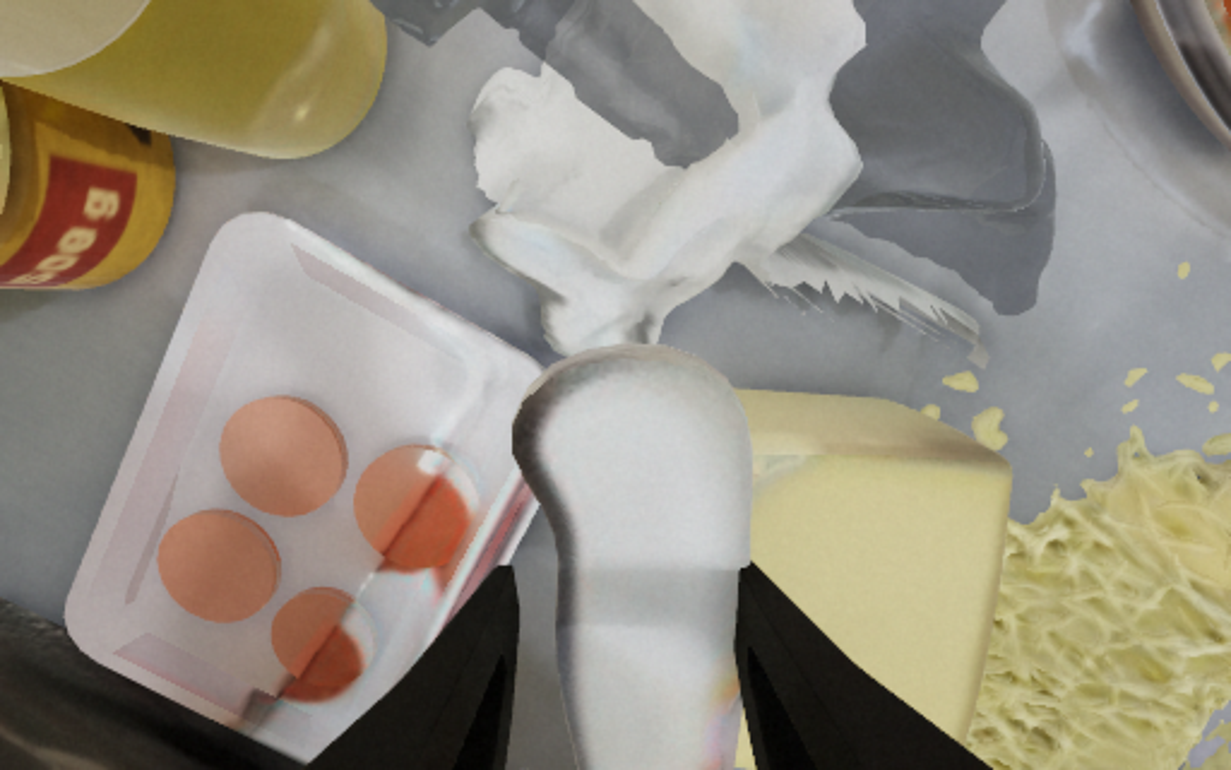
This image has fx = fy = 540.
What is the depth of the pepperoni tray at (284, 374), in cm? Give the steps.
Actual size ≈ 13.2 cm
Edges: (142, 415), (470, 579)
Size in the image = √((470 − 142)² + (579 − 415)²) = 367 px
Distance = focal length × actual size ÷ size in the image = 540 × 13.2 ÷ 367 = 19.4 cm
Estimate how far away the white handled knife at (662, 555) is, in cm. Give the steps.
Actual size ≈ 3.3 cm
Edges: (557, 555), (749, 555)
Size in the image = 749 − 557 = 192 px
Distance = focal length × actual size ÷ size in the image = 540 × 3.3 ÷ 192 = 9.3 cm
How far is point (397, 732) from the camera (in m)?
0.059
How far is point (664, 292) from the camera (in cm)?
16.9
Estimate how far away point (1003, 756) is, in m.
0.224
